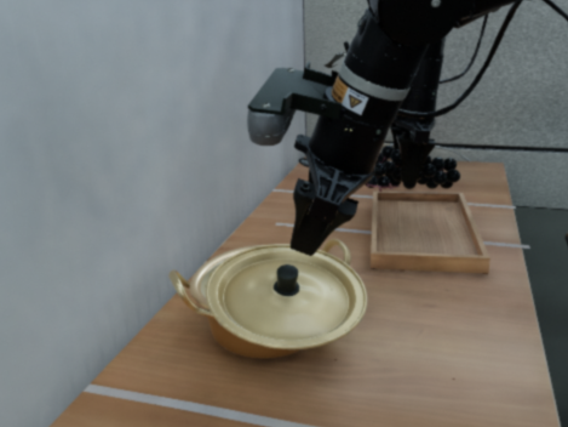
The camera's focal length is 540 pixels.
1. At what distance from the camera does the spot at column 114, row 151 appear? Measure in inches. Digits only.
22.4
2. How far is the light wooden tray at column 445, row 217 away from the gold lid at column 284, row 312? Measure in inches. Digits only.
18.2
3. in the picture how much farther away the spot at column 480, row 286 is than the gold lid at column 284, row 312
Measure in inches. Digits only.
6.9
